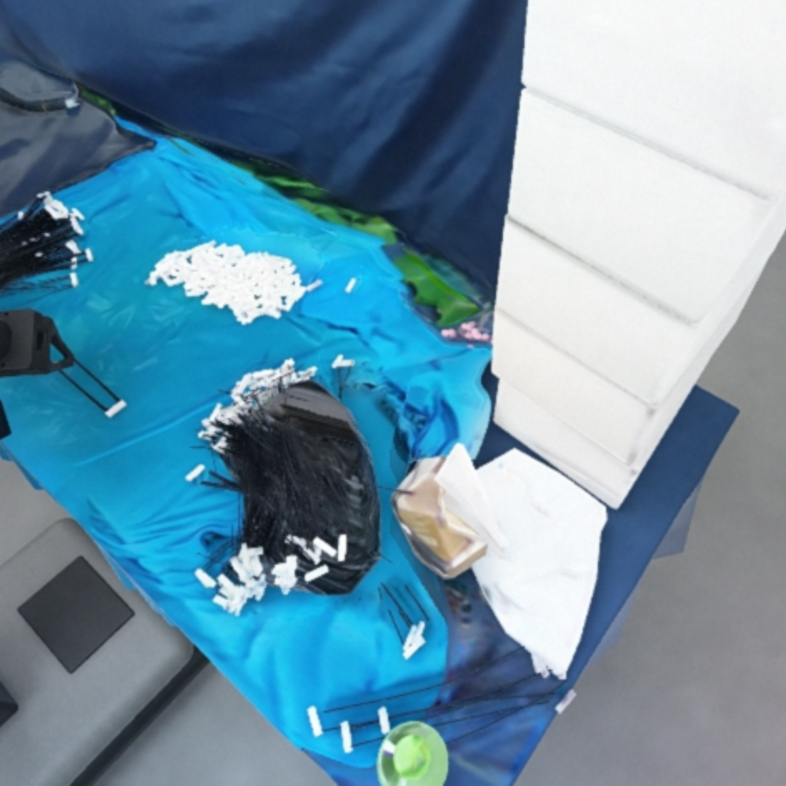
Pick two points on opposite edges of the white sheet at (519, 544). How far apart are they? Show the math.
Real span ≈ 23.9 cm
Edges: (434, 481), (591, 598)
Span in pixels = √((591 - 434)² + (598 - 481)²) = 196 px
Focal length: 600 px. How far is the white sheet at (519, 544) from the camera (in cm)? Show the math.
Depth = focal length · real span / span in pixels = 600 · 23.9 / 196 = 73.2 cm
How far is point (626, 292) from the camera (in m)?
0.55
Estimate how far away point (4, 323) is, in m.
0.64
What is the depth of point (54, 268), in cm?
106.6
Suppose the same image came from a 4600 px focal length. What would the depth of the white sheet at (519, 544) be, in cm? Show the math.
Depth = focal length · real span / span in pixels = 4600 · 23.9 / 196 = 560.9 cm
